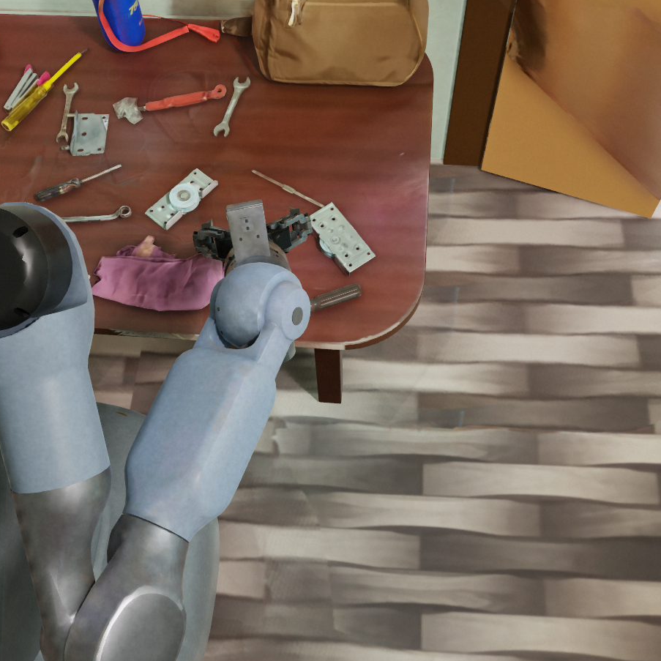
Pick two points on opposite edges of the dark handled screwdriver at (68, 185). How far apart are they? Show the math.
True size ≈ 13.9 cm
Endpoints: (36, 197), (120, 166)
Size in pixels = √((120 - 36)² + (197 - 166)²) = 90 px
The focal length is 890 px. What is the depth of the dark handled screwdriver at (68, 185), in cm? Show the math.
Distance = focal length · true size / size in pixels = 890 · 13.9 / 90 = 137.5 cm
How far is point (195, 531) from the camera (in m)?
0.842
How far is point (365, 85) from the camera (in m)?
1.442
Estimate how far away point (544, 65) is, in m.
1.600
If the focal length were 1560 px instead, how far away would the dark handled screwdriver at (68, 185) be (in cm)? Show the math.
Distance = focal length · true size / size in pixels = 1560 · 13.9 / 90 = 240.9 cm
